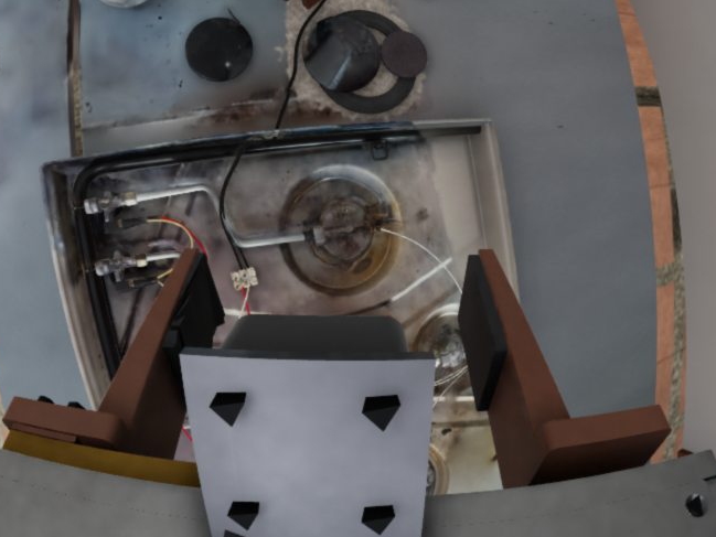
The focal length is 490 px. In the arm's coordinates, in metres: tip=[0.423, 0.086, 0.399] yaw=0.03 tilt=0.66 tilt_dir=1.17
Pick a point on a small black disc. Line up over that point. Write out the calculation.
Small black disc: at (213, 61)
Going straight down, the gripper lands at: (242, 240)
Offset right in the image ≈ -0.032 m
Offset up in the image ≈ 0.186 m
Image right, in the arm's axes = (cos(yaw), sin(yaw)) = (cos(0.03), sin(0.03)) = (1.000, 0.030)
Image up, in the arm's axes = (-sin(yaw), cos(yaw)) = (-0.030, 1.000)
Move = offset right × image right + offset up × image up = -0.032 × (1.000, 0.030) + 0.186 × (-0.030, 1.000) = (-0.038, 0.185) m
Goal = tip + move = (0.423, 0.086) + (-0.038, 0.185) = (0.385, 0.271) m
Length of the move = √((-0.038)² + 0.185²) = 0.189 m
Lined up before the move (within 0.02 m)? 0.189 ≥ 0.02, so no
